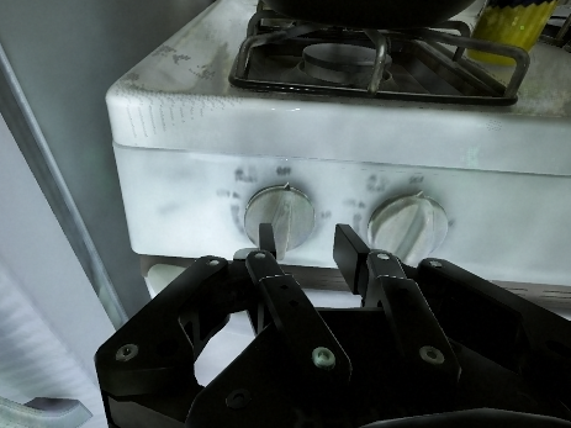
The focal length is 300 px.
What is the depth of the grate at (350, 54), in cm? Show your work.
Actual size ≈ 20.4 cm
Endpoints: (240, 43), (526, 73)
Size in the image = √((526 - 240)² + (73 - 43)²) = 288 px
Depth = focal length · actual size / size in the image = 300 · 20.4 / 288 = 21.2 cm
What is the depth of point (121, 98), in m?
0.188
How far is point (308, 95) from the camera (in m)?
0.229
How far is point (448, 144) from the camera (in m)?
0.190
